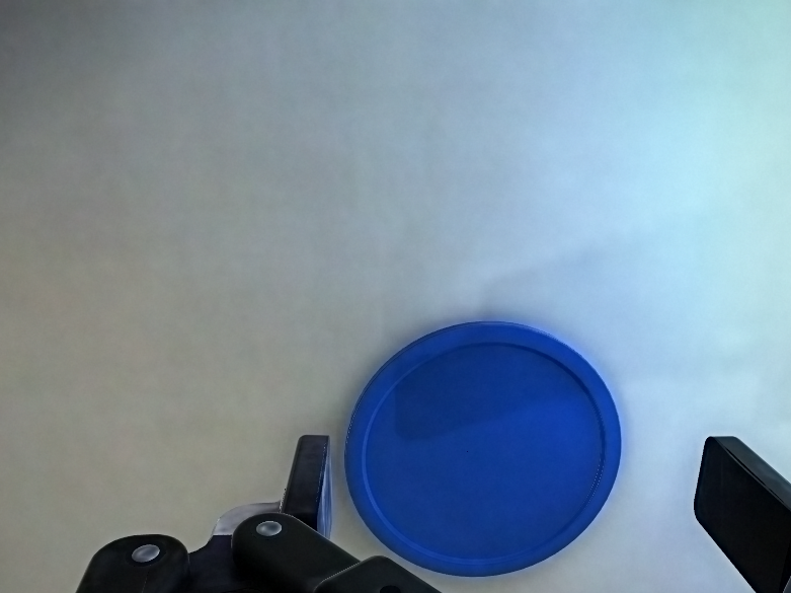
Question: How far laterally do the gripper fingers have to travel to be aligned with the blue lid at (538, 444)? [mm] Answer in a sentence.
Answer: The side offset from the fingertips to the blue lid at (538, 444) works out to 11 mm right.

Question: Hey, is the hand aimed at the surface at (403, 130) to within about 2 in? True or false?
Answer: false

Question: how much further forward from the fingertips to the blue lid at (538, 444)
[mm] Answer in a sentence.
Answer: The blue lid at (538, 444) lies ahead of the gripper tips, along the gripper axis, by 12 mm.

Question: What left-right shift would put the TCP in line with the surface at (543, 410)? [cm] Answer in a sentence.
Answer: Lining my fingers up with the surface at (543, 410) takes a sideways move of 1 cm right.

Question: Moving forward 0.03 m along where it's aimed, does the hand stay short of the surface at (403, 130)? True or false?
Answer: false

